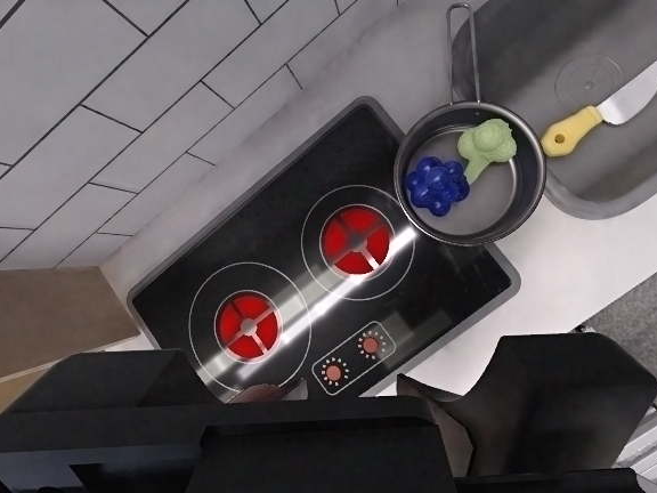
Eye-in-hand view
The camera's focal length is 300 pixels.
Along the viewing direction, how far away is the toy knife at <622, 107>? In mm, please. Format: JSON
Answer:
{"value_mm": 239}
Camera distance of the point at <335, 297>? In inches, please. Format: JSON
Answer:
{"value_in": 9.4}
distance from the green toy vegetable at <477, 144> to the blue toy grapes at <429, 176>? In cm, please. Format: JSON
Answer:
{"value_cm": 4.0}
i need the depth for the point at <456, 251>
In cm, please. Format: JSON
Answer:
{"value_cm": 21.6}
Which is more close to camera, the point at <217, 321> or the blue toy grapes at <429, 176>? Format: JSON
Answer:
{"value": "blue toy grapes at <429, 176>"}
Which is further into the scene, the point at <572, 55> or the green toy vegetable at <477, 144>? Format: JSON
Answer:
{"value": "point at <572, 55>"}
